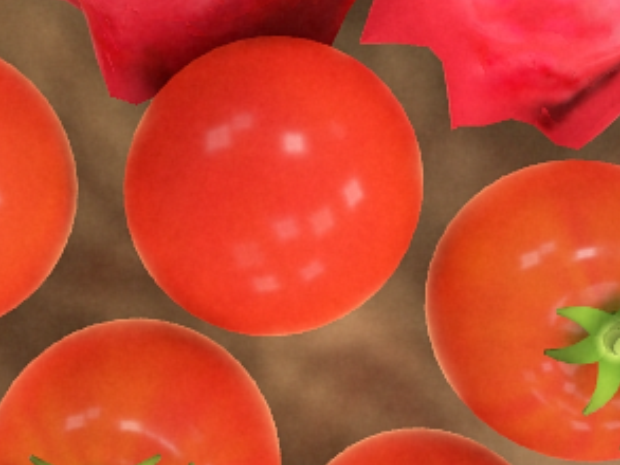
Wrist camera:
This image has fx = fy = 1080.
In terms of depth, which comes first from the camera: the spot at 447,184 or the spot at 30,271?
the spot at 30,271
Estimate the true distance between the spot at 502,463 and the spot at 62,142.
11 cm
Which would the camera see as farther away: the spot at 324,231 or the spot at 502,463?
the spot at 502,463
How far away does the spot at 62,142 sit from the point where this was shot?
22 cm
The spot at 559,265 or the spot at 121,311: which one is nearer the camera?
the spot at 559,265
